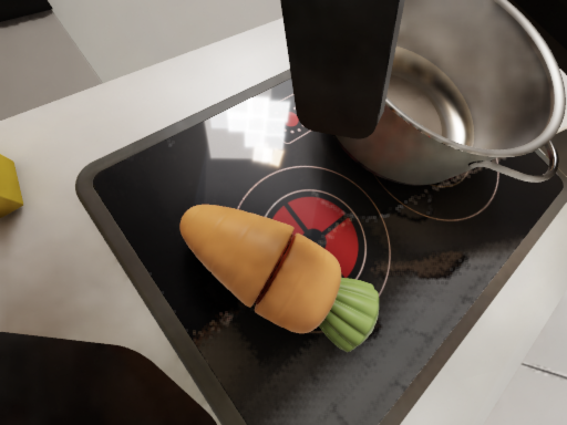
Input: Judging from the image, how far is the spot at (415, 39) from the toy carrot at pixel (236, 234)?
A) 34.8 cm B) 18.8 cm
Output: B)
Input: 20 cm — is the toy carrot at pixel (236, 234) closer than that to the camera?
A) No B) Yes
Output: B)
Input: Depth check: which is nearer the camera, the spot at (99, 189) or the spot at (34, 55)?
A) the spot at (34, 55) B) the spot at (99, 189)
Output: B)
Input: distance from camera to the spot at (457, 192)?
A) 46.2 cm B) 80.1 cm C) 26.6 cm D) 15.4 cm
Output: D)
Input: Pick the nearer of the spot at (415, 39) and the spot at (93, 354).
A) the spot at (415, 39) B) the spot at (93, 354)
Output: B)
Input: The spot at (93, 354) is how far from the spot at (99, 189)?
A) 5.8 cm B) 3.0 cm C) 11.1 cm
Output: C)
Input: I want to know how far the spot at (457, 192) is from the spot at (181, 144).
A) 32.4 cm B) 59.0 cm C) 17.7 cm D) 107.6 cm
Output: C)
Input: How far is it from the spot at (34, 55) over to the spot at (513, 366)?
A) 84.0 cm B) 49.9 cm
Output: B)
